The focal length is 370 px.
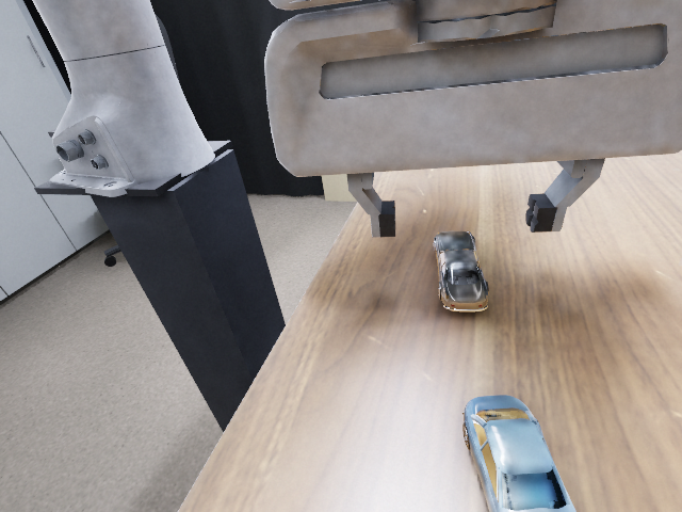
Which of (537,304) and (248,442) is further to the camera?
(537,304)

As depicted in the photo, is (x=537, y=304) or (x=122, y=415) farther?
(x=122, y=415)

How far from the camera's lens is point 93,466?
1.086m

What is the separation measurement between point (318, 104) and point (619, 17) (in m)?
0.125

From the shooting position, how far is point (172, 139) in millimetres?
449

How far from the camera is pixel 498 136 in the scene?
0.568ft

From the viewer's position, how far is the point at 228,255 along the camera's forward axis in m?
0.550

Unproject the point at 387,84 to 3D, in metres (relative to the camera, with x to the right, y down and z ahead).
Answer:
(0.021, -0.079, 0.169)

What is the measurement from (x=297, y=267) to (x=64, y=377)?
101.4 centimetres

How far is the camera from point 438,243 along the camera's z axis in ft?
0.829

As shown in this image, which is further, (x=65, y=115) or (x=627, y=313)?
(x=65, y=115)

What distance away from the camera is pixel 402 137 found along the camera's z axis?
179 millimetres

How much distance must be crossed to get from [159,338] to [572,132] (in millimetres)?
1630

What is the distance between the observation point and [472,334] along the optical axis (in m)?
0.199

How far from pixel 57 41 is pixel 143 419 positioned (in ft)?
3.813

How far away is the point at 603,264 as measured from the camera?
0.232 m

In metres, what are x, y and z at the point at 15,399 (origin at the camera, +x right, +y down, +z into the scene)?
(-1.184, 0.521, 1.335)
